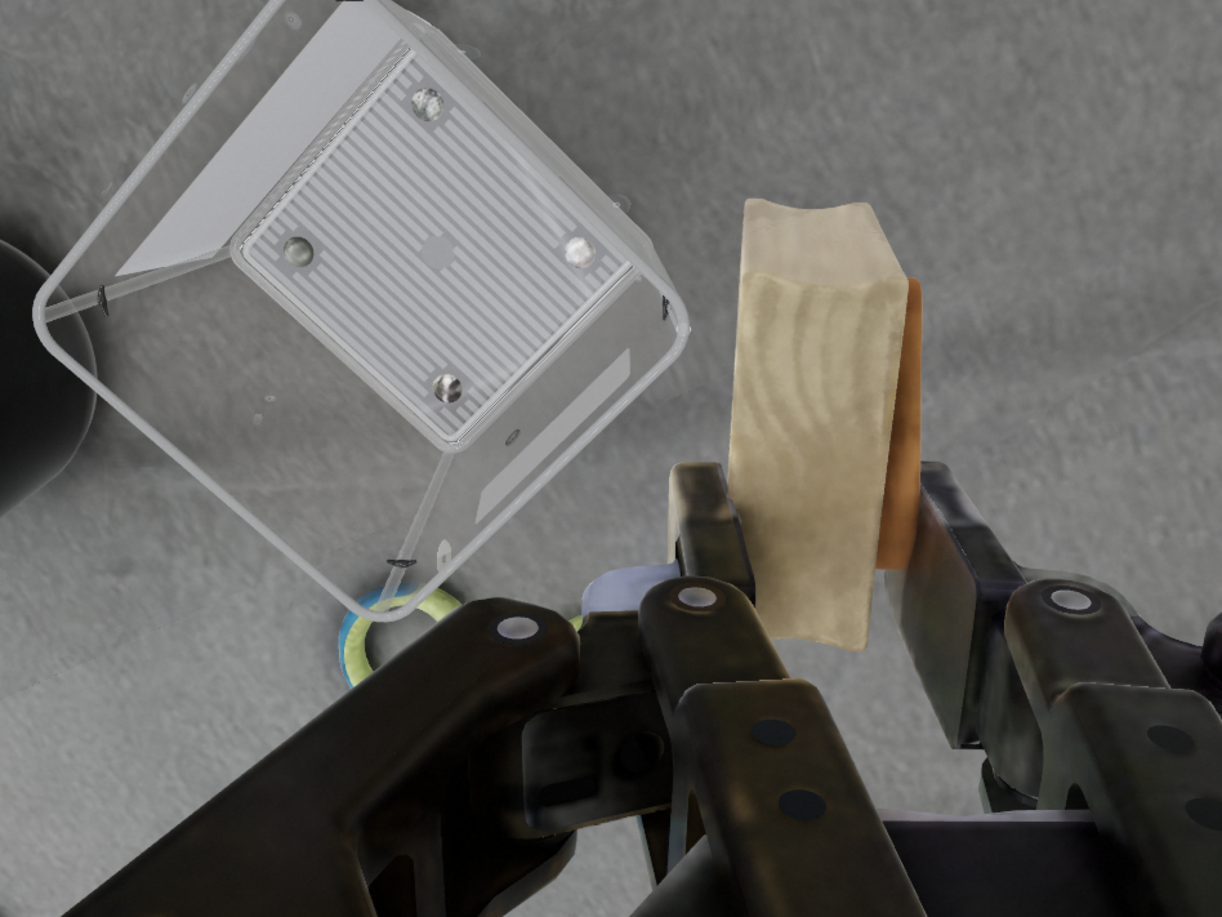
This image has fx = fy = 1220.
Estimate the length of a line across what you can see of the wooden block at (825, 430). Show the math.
Real size ≈ 6.4 cm
Endpoints: (817, 642), (834, 207)
Apparent size = √((834 - 817)² + (642 - 207)²) = 435 px
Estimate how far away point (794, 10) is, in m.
0.287
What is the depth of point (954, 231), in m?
0.301
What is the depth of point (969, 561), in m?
0.139
